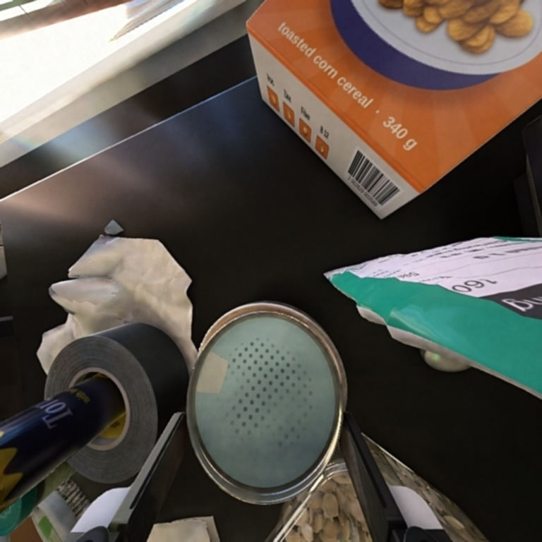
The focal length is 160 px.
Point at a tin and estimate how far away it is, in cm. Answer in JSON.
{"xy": [236, 430], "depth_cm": 8.3}
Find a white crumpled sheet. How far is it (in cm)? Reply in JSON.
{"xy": [145, 267], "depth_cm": 21.8}
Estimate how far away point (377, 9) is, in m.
0.113
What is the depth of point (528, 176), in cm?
13.1
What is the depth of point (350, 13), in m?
0.117
